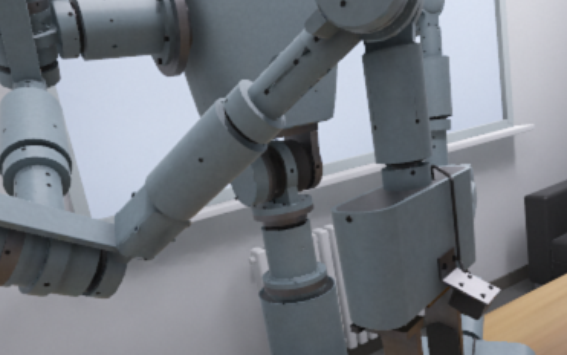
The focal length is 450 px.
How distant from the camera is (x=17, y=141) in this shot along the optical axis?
477mm

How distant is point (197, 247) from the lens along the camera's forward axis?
1739 millimetres

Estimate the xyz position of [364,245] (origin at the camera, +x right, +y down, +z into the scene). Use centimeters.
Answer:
(5.2, 4.5, 28.8)

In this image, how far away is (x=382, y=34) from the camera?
0.295m

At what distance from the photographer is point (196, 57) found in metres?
0.752

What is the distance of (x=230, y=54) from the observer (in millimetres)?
725

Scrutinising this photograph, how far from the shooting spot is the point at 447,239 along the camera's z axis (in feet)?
1.128

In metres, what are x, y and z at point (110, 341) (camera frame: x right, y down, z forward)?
(-0.633, 0.606, 1.591)

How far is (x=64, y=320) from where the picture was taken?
1.519 metres

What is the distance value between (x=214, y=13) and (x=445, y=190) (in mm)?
501

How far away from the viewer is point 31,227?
1.170 feet

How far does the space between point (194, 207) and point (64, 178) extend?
0.208 metres

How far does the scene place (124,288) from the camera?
161.2 centimetres

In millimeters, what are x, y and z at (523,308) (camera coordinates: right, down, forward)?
(482, 266, 896)
